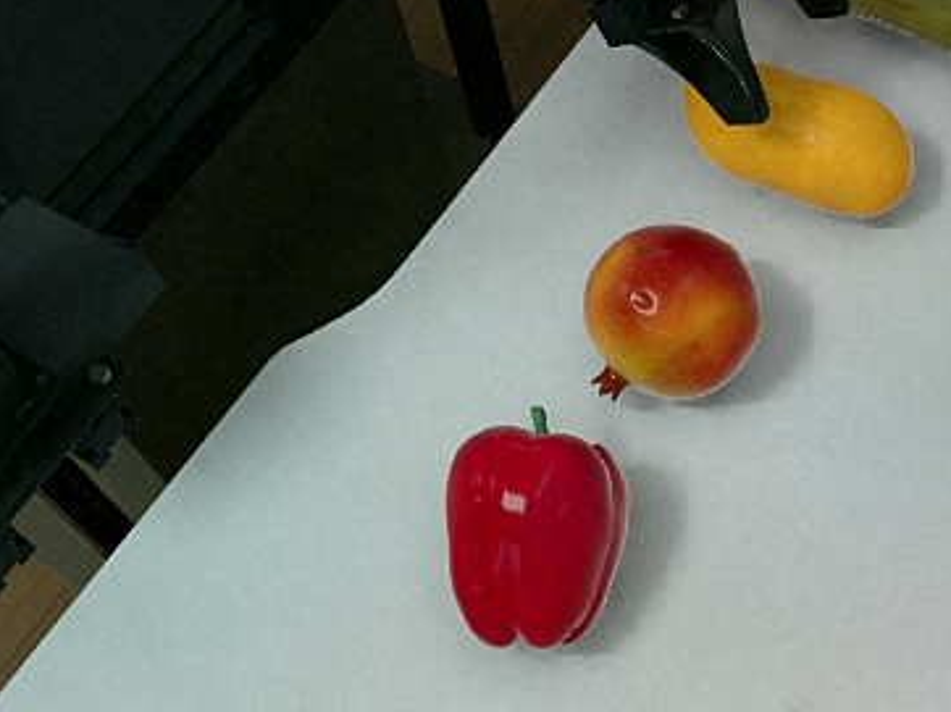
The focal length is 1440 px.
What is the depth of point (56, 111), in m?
0.790
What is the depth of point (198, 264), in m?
1.100
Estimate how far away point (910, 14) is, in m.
0.727
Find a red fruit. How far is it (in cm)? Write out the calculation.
Position in the image: (658, 298)
Opposite edges: (583, 314), (761, 308)
Apparent size = sqrt((761 - 583)^2 + (314 - 308)^2) = 178 px
Physical size: about 7.7 cm
Depth = focal length * physical size / apparent size = 1440 * 7.7 / 178 = 62.3 cm
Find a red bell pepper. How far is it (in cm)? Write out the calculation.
Position in the image: (550, 566)
Opposite edges: (537, 405), (537, 648)
Apparent size = 648 - 405 = 243 px
Physical size: about 10.1 cm
Depth = focal length * physical size / apparent size = 1440 * 10.1 / 243 = 59.9 cm
